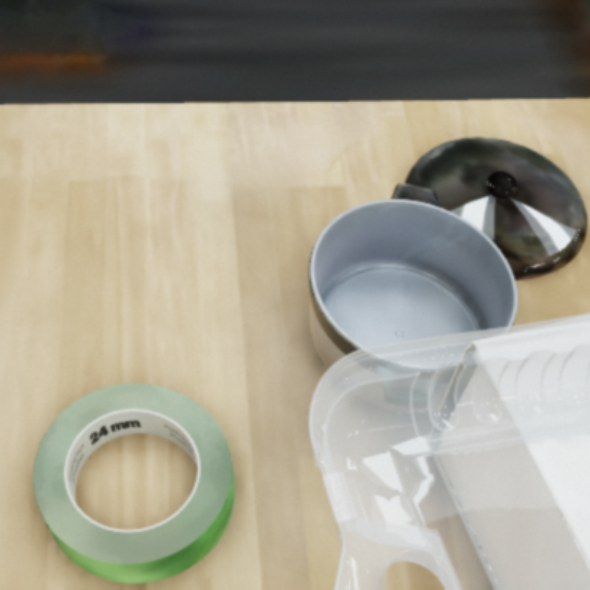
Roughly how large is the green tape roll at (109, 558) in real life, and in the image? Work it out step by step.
Actual size ≈ 11.1 cm
Edge pixels: (33, 483), (235, 483)
Size in pixels = 235 − 33 = 202 px
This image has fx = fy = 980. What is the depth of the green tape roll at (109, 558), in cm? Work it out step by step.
Depth = focal length × actual size ÷ size in pixels = 980 × 11.1 ÷ 202 = 53.9 cm
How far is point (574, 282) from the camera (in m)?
0.642
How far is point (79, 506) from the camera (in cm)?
55.4
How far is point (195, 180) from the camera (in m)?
0.698
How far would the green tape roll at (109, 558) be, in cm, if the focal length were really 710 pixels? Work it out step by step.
Depth = focal length × actual size ÷ size in pixels = 710 × 11.1 ÷ 202 = 39.0 cm
